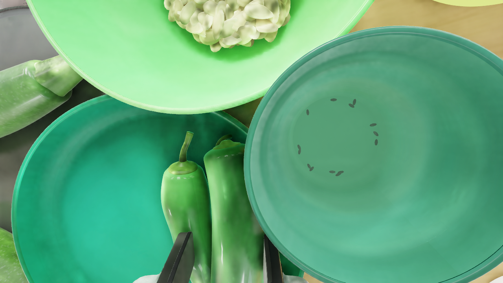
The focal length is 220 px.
- Estimate the left/right move needed to align the gripper with the pumpkin seeds at (222, 32).
- 0.004m left.
- The point at (105, 40) - right of the hand or not? Yes or no?
- No.
- Work out whether, in its camera frame, the gripper shifts up or down to point straight at the pumpkin seeds at (222, 32).
- Up.
